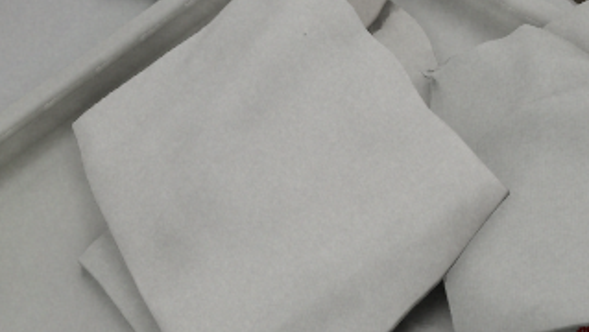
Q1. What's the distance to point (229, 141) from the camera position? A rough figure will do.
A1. 44cm

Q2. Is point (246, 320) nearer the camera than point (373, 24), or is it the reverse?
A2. point (246, 320)

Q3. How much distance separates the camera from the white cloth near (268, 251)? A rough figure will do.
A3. 42cm

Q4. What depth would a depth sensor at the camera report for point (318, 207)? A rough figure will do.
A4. 42cm

